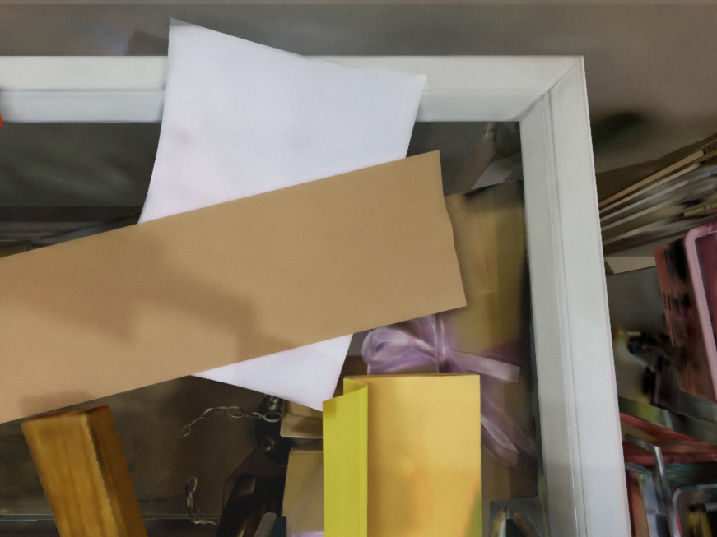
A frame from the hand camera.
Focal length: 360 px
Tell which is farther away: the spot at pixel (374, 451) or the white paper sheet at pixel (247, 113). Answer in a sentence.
As for the spot at pixel (374, 451) and the white paper sheet at pixel (247, 113), the farther away is the white paper sheet at pixel (247, 113).
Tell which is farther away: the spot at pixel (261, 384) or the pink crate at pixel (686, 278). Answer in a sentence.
As for the spot at pixel (261, 384) and the pink crate at pixel (686, 278), the farther away is the pink crate at pixel (686, 278).
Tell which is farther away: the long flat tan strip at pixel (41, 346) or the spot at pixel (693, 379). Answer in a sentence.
As for the long flat tan strip at pixel (41, 346) and the spot at pixel (693, 379), the farther away is the spot at pixel (693, 379).
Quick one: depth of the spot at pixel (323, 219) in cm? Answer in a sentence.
Seen from the camera, the spot at pixel (323, 219) lies at a depth of 24.7 cm.
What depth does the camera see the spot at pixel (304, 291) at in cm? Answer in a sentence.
In camera coordinates, the spot at pixel (304, 291) has a depth of 24.0 cm.
